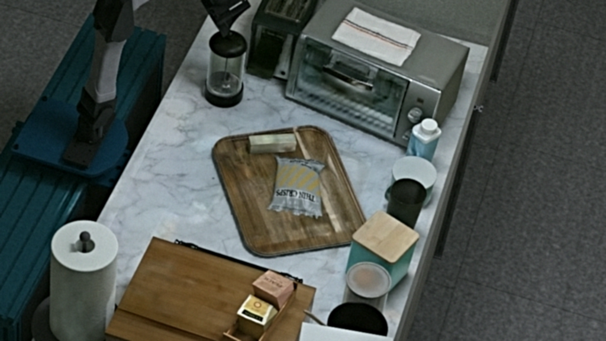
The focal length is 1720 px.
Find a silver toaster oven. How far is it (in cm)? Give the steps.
Location: (358, 83)
Edges: (297, 39), (454, 103)
Apparent span = sqrt((454 - 297)**2 + (103 - 39)**2) = 170 px
True span ~ 44.5 cm
Distance = focal length * true span / apparent span = 1720 * 44.5 / 170 = 450.2 cm
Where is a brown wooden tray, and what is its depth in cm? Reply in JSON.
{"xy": [274, 232], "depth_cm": 417.1}
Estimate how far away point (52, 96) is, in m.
4.52
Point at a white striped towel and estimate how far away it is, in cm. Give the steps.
Location: (371, 30)
Edges: (340, 22), (411, 51)
Apparent span = sqrt((411 - 340)**2 + (51 - 22)**2) = 77 px
True span ~ 19.8 cm
Distance = focal length * true span / apparent span = 1720 * 19.8 / 77 = 442.3 cm
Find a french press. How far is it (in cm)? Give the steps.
Location: (219, 46)
Edges: (209, 43), (247, 43)
Apparent span = 247 - 209 = 38 px
True span ~ 9.7 cm
Distance = focal length * true span / apparent span = 1720 * 9.7 / 38 = 439.1 cm
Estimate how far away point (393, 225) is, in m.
4.05
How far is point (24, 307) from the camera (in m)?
4.08
